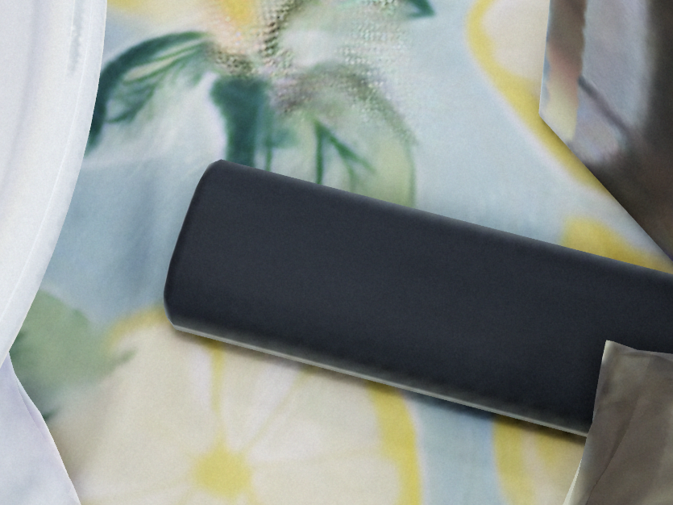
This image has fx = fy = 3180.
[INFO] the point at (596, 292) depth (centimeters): 53.7
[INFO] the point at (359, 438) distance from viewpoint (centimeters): 54.4
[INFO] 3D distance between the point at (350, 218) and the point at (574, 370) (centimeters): 4.7
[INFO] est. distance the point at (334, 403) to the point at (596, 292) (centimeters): 4.9
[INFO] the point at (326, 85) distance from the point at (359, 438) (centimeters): 7.1
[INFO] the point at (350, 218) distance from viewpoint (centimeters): 54.4
